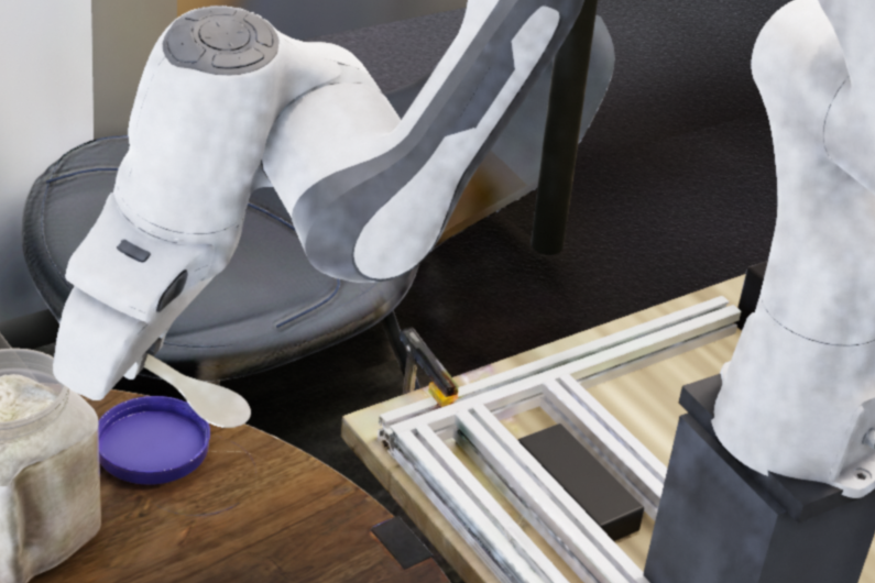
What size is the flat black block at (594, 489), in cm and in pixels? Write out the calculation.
True size: about 15.4 cm
Endpoints: (537, 432), (636, 531)
Apparent size = sqrt((636 - 537)^2 + (531 - 432)^2) = 140 px
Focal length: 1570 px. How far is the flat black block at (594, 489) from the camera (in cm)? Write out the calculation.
Depth = focal length * true size / apparent size = 1570 * 15.4 / 140 = 172.7 cm
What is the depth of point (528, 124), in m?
2.84
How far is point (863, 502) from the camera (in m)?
1.40
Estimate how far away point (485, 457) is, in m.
1.68
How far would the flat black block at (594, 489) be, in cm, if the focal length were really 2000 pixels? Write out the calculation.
Depth = focal length * true size / apparent size = 2000 * 15.4 / 140 = 220.0 cm
